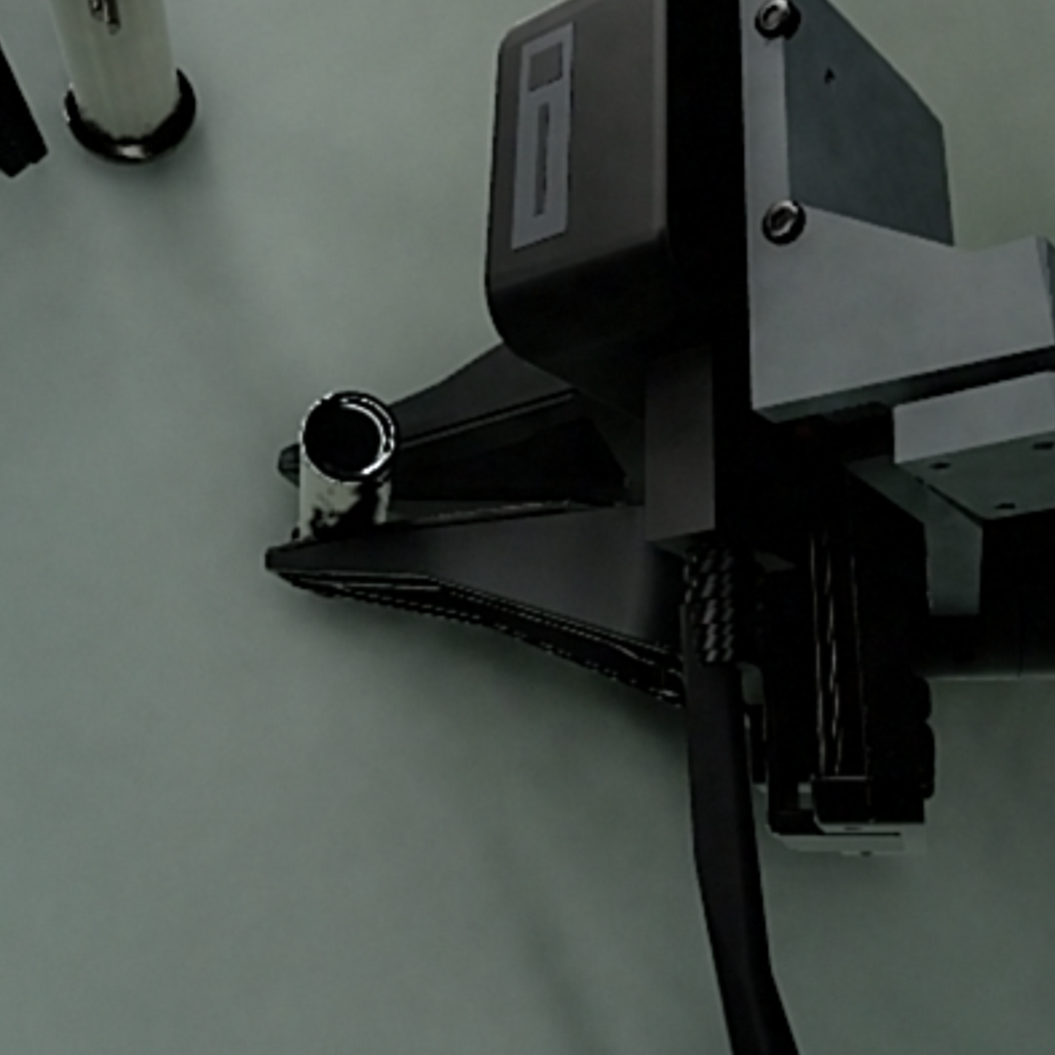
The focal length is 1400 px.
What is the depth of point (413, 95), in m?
0.296
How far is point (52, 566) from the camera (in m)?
0.246
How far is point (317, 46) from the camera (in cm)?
29.6
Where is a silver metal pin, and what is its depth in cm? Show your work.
Pixel: (346, 453)
Edge pixels: (299, 463), (393, 472)
Size in pixels = sqrt((393 - 299)^2 + (472 - 463)^2) = 94 px
Actual size ≈ 1.3 cm
Distance from the camera = focal length * actual size / size in pixels = 1400 * 1.3 / 94 = 19.4 cm
